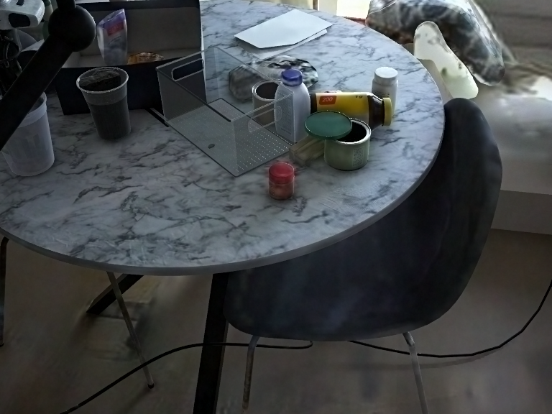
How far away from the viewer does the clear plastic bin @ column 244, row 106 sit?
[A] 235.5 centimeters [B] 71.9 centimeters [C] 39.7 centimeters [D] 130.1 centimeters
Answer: D
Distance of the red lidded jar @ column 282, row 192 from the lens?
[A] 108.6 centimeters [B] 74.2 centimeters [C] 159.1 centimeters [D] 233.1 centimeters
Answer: A
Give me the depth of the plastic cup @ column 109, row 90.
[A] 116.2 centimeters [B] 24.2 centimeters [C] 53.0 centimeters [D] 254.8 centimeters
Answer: A
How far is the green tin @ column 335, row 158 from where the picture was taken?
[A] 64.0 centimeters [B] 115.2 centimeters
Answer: B
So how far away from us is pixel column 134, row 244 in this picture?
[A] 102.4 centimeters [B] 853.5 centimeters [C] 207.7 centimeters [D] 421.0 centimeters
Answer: A
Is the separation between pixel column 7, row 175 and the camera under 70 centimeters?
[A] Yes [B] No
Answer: B
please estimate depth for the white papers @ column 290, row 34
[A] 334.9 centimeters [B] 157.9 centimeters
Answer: B
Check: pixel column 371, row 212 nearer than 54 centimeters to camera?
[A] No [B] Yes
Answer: A
